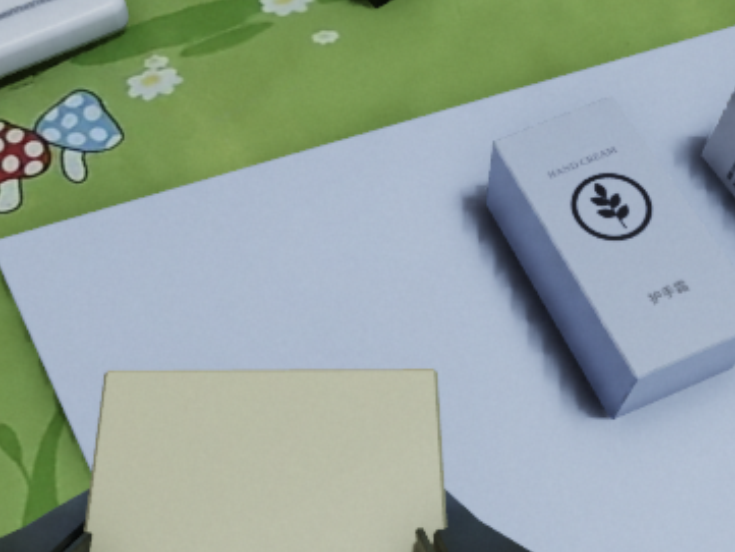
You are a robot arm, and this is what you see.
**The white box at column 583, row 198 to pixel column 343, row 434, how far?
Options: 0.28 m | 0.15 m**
0.15 m

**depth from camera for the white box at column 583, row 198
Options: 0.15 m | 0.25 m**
0.25 m

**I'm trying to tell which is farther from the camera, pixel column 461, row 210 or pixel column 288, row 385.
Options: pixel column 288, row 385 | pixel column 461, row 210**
pixel column 461, row 210

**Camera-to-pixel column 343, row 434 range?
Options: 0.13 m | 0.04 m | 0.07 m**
0.13 m

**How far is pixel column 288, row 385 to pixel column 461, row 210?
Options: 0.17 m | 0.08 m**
0.17 m

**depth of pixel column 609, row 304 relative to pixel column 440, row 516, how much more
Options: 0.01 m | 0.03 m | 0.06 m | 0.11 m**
0.11 m

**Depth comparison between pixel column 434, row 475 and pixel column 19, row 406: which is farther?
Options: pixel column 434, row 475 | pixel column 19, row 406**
pixel column 19, row 406

